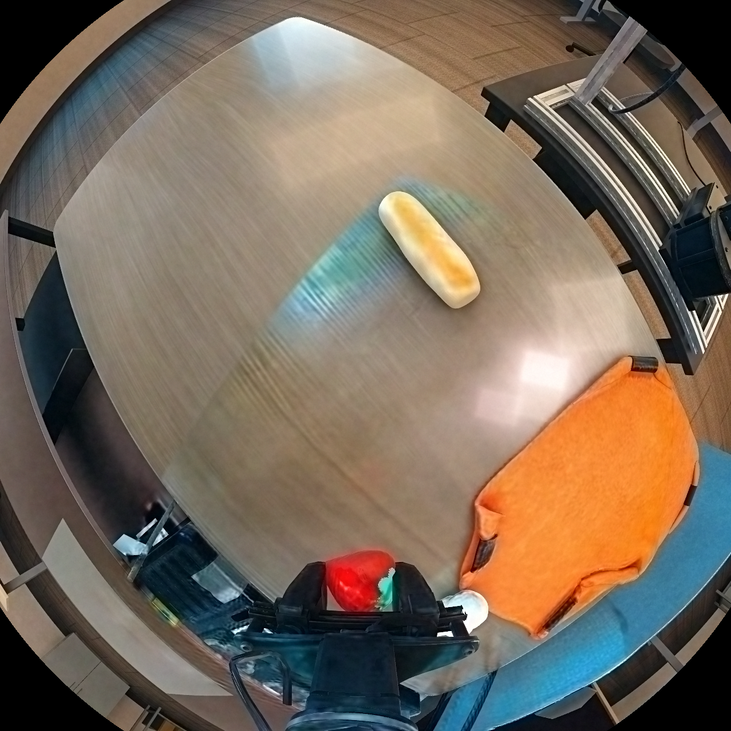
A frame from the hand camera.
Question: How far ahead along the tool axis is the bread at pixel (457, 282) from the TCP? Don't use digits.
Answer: Eleven millimetres.

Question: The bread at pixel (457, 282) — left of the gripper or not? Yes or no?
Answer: No.

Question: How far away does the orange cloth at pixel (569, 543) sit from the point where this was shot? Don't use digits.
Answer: Two hundred one millimetres.

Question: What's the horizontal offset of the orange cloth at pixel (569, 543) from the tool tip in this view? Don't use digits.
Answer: One hundred ninety-three millimetres right.

